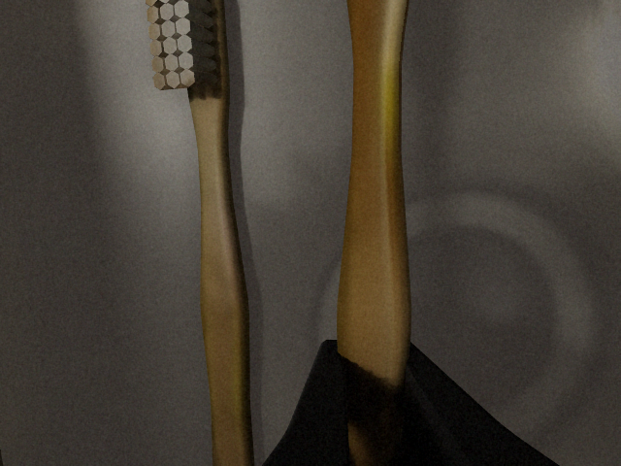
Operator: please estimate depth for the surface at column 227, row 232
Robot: Approximately 112 mm.
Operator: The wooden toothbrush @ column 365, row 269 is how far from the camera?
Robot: Depth: 74 mm.
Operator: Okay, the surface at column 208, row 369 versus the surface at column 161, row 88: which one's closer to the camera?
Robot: The surface at column 161, row 88 sits closer.
